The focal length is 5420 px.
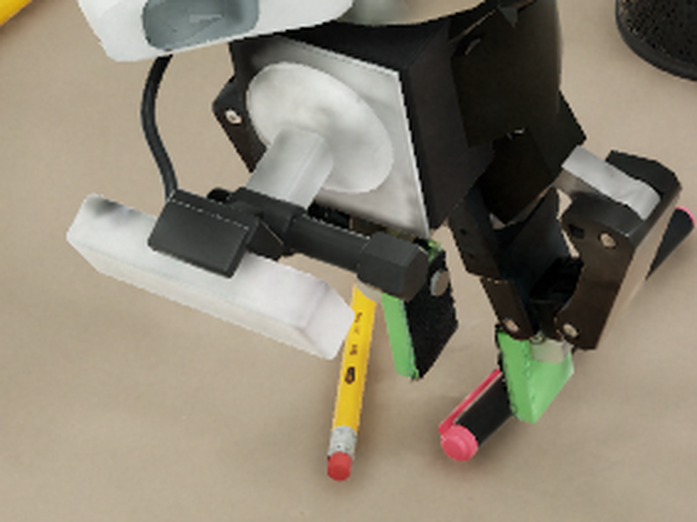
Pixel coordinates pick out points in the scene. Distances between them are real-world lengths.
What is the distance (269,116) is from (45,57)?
32.0cm

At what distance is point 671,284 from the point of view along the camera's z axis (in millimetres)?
1610

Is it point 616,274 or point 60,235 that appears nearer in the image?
point 616,274

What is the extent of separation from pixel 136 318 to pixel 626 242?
0.22 m

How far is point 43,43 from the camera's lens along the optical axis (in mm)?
1727

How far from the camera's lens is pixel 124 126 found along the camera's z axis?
5.536ft

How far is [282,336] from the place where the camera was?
1.38 m

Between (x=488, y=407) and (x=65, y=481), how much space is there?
0.402 ft

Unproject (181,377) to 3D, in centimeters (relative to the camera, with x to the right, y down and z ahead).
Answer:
(-4.9, 3.4, 158.0)

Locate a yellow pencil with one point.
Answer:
(346, 439)

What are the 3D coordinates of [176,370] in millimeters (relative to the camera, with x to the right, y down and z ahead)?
(-50, 32, 1583)

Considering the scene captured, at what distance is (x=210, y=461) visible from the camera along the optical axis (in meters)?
1.55

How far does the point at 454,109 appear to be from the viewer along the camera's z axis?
1.42 meters

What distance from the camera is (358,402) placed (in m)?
1.56

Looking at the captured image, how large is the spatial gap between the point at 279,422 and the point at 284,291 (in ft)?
0.65

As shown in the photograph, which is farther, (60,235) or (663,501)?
(60,235)

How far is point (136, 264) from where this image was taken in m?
1.39
